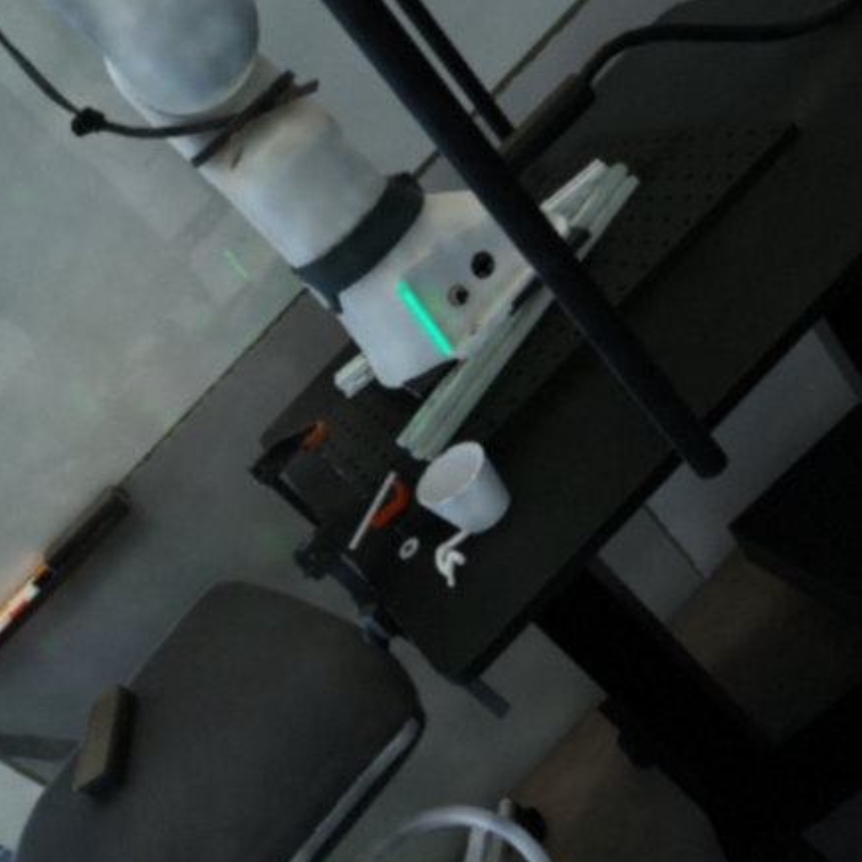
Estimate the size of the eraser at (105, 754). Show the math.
Real size ≈ 13.1 cm
Edges: (96, 800), (121, 685)
Size in pixels = sqrt((121 - 96)^2 + (800 - 685)^2) = 118 px
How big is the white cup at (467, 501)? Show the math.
Real size ≈ 6.7 cm
Edges: (438, 455), (485, 530)
Size in pixels = sqrt((485 - 438)^2 + (530 - 455)^2) = 89 px
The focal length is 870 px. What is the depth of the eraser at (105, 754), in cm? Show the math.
Distance = focal length * real size / size in pixels = 870 * 13.1 / 118 = 96.6 cm
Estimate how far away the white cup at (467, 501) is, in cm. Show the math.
Distance = focal length * real size / size in pixels = 870 * 6.7 / 89 = 65.5 cm
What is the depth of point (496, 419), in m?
0.696
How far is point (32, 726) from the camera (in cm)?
121.1
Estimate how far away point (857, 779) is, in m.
1.086
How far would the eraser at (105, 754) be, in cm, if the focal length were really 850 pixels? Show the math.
Distance = focal length * real size / size in pixels = 850 * 13.1 / 118 = 94.4 cm
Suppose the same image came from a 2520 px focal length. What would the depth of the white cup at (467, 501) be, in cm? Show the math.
Distance = focal length * real size / size in pixels = 2520 * 6.7 / 89 = 189.7 cm
